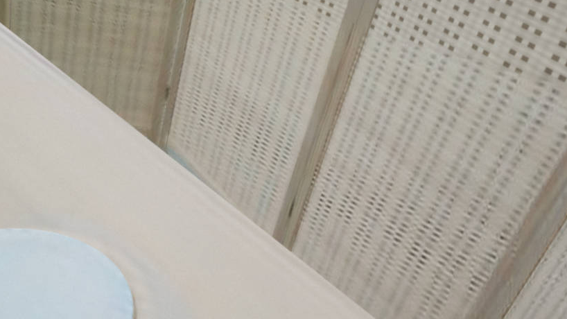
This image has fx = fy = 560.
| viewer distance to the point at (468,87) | 85.8 centimetres |
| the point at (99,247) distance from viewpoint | 19.7 centimetres |
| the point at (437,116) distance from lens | 91.4 centimetres |
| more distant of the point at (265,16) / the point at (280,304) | The point at (265,16) |
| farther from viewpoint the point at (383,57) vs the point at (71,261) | The point at (383,57) |
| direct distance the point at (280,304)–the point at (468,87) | 73.8 centimetres |
